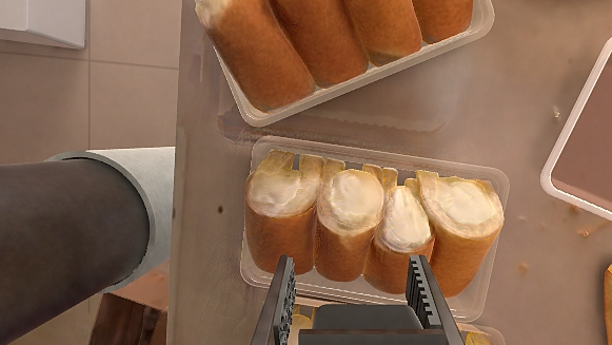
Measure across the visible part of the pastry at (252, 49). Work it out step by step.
True size ≈ 5.0 cm
Endpoints: (225, 65), (283, 32)
Size in the image = √((283 − 225)² + (65 − 32)²) = 67 px
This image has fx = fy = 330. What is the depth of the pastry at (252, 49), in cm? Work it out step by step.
Distance from the camera = focal length × true size / size in the image = 330 × 5.0 / 67 = 24.6 cm
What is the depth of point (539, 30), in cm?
27.3
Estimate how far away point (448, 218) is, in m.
0.240
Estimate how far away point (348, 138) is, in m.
0.296
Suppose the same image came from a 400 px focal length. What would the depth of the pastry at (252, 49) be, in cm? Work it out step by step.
Distance from the camera = focal length × true size / size in the image = 400 × 5.0 / 67 = 29.9 cm
